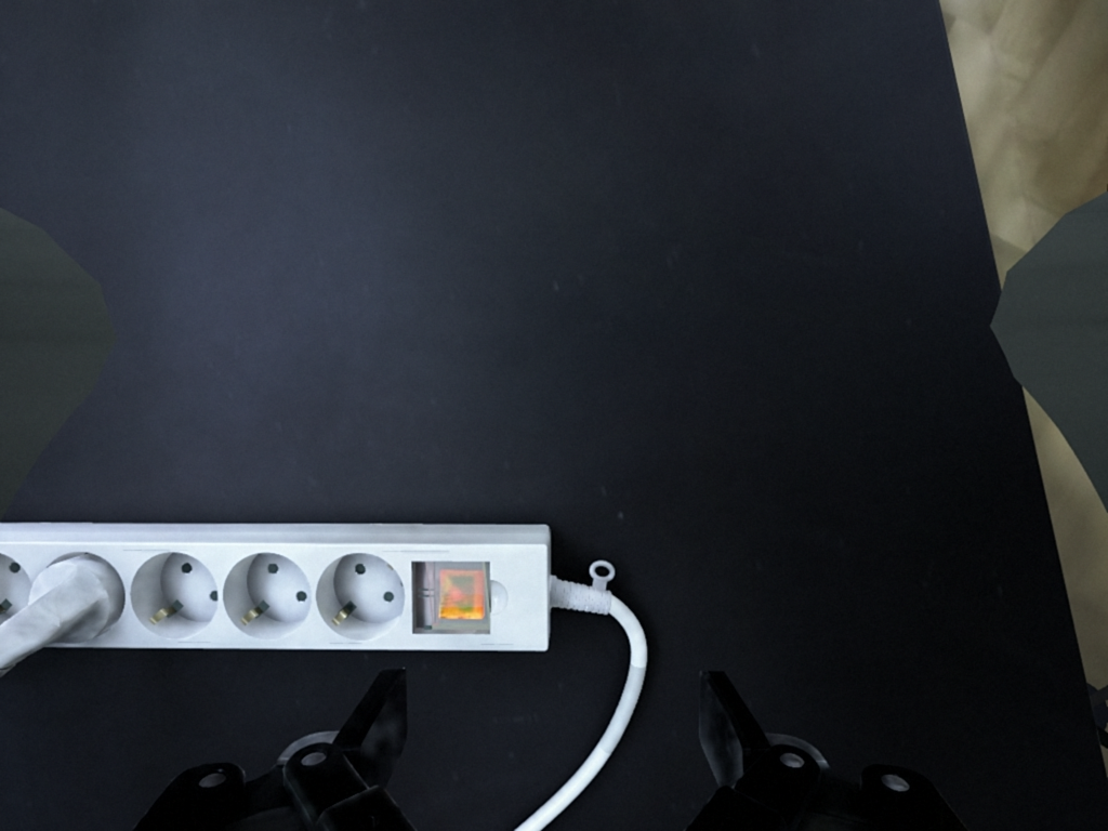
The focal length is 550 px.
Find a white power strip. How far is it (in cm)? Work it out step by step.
Position in the image: (278, 588)
Edge pixels: (306, 649), (307, 523)
Size in the image = sqrt((307 - 306)^2 + (649 - 523)^2) = 126 px
Physical size: about 5.9 cm
Distance = focal length * physical size / size in the image = 550 * 5.9 / 126 = 25.8 cm
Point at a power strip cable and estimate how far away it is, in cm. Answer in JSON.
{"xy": [622, 717], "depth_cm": 27.3}
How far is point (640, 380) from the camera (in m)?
0.277
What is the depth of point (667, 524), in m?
0.280
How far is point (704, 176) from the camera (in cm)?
27.2
